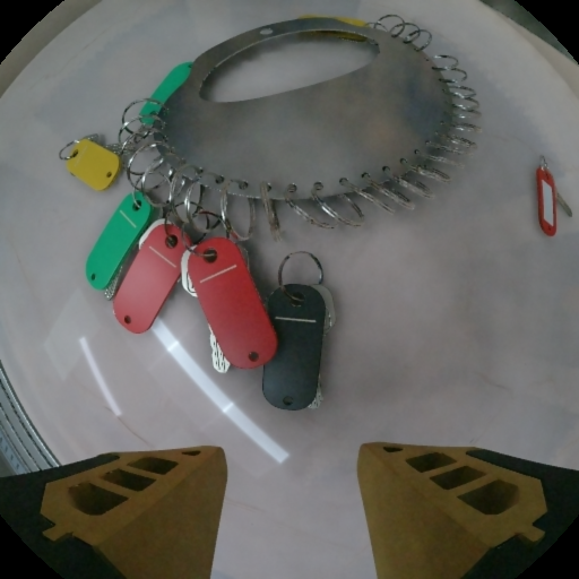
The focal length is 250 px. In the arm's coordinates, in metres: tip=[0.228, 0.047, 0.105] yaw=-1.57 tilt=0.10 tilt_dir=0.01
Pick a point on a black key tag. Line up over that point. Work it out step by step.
Black key tag: pixel (309, 318)
Going straight down, the gripper lands at: (291, 424)
Offset right in the image: about 0.007 m
Offset up in the image: about 0.047 m
Image right, in the arm's axes = (cos(yaw), sin(yaw)) = (cos(-1.57), sin(-1.57)) = (0.001, -1.000)
Image up, in the arm's axes = (-sin(yaw), cos(yaw)) = (1.000, 0.001)
Move = offset right * image right + offset up * image up = 0.007 * (0.001, -1.000) + 0.047 * (1.000, 0.001) = (0.047, -0.007) m
Goal = tip + move = (0.228, 0.047) + (0.047, -0.007) = (0.275, 0.040) m
Length of the move = sqrt(0.047^2 + (-0.007)^2) = 0.048 m
Lined up to begin with (within 0.02 m)? 0.048 >= 0.02, so no
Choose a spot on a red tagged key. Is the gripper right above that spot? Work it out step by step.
Red tagged key: pixel (545, 198)
Going straight down, the gripper lands at: (291, 424)
Offset right in the image: about 0.169 m
Offset up in the image: about 0.118 m
Image right, in the arm's axes = (cos(yaw), sin(yaw)) = (cos(-1.57), sin(-1.57)) = (0.001, -1.000)
Image up, in the arm's axes = (-sin(yaw), cos(yaw)) = (1.000, 0.001)
Move = offset right * image right + offset up * image up = 0.169 * (0.001, -1.000) + 0.118 * (1.000, 0.001) = (0.118, -0.169) m
Goal = tip + move = (0.228, 0.047) + (0.118, -0.169) = (0.346, -0.122) m
Length of the move = sqrt(0.118^2 + (-0.169)^2) = 0.206 m
Lined up (within 0.02 m)? 0.206 >= 0.02, so no
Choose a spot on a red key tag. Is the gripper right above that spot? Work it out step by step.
Red key tag: pixel (143, 282)
Going straight down, the gripper lands at: (291, 424)
Offset right in the image: about -0.062 m
Offset up in the image: about 0.061 m
Image right, in the arm's axes = (cos(yaw), sin(yaw)) = (cos(-1.57), sin(-1.57)) = (0.001, -1.000)
Image up, in the arm's axes = (-sin(yaw), cos(yaw)) = (1.000, 0.001)
Move = offset right * image right + offset up * image up = -0.062 * (0.001, -1.000) + 0.061 * (1.000, 0.001) = (0.061, 0.062) m
Goal = tip + move = (0.228, 0.047) + (0.061, 0.062) = (0.289, 0.109) m
Length of the move = sqrt(0.061^2 + 0.062^2) = 0.087 m
Lined up (within 0.02 m)? 0.087 >= 0.02, so no
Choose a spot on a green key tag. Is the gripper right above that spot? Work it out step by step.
Green key tag: pixel (107, 275)
Going straight down, the gripper lands at: (291, 424)
Offset right in the image: about -0.083 m
Offset up in the image: about 0.064 m
Image right, in the arm's axes = (cos(yaw), sin(yaw)) = (cos(-1.57), sin(-1.57)) = (0.001, -1.000)
Image up, in the arm's axes = (-sin(yaw), cos(yaw)) = (1.000, 0.001)
Move = offset right * image right + offset up * image up = -0.083 * (0.001, -1.000) + 0.064 * (1.000, 0.001) = (0.064, 0.083) m
Goal = tip + move = (0.228, 0.047) + (0.064, 0.083) = (0.292, 0.130) m
Length of the move = sqrt(0.064^2 + 0.083^2) = 0.105 m
Lined up (within 0.02 m)? 0.105 >= 0.02, so no
